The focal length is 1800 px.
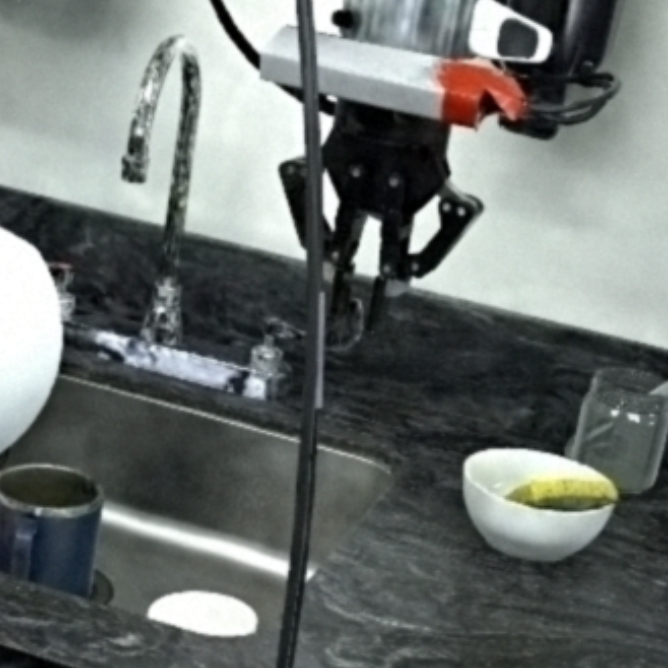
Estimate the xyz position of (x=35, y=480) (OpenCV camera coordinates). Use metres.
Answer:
(-0.250, 0.122, 1.495)

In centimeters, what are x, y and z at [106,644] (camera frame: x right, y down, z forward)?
(-14.3, 19.5, 111.5)

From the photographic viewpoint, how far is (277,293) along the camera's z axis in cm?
163.8

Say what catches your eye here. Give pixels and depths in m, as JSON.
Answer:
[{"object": "clear jar", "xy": [616, 431], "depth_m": 1.473}, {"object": "white bowl", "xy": [535, 535], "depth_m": 1.311}, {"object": "faucet spout", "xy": [137, 139], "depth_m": 1.418}]

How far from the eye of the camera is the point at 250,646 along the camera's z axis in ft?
3.750

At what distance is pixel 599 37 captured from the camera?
1.411 meters

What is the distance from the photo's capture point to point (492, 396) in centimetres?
160.0

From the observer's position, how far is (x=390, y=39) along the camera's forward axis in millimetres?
1103

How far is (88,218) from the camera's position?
5.504 feet

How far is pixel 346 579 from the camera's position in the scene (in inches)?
49.57

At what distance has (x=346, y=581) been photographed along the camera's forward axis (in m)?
1.256
